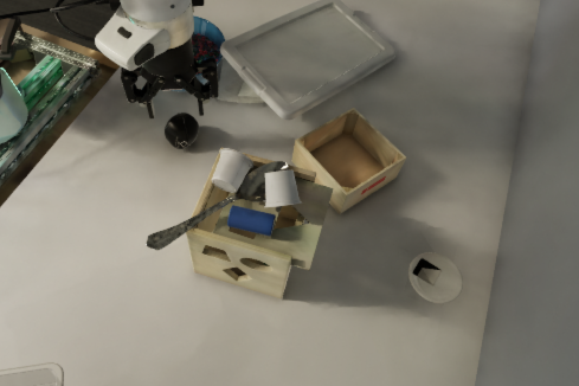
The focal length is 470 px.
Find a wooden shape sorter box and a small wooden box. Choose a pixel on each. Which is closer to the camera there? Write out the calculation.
Wooden shape sorter box: at (211, 262), depth ~ 65.7 cm
Small wooden box: at (349, 153), depth ~ 84.0 cm
Depths: 65.7 < 84.0
Closer to the camera: wooden shape sorter box
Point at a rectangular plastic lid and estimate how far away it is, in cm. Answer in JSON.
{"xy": [288, 59], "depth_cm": 89.6}
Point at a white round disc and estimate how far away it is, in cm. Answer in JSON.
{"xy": [430, 284], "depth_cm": 71.3}
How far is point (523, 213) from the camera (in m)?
0.702
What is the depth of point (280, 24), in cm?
93.4
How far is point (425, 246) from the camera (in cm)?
75.0
